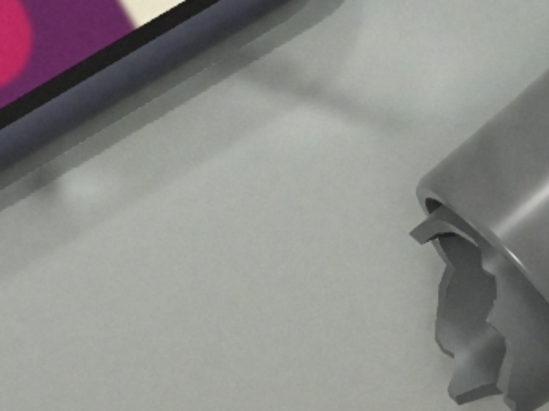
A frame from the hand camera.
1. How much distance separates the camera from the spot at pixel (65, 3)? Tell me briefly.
It's roughly 13.5 centimeters from the lens.
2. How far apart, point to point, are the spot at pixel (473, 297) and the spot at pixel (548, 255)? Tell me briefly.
Looks like 2.3 centimeters.
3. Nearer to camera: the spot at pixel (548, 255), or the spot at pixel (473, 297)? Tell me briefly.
Should be the spot at pixel (548, 255).
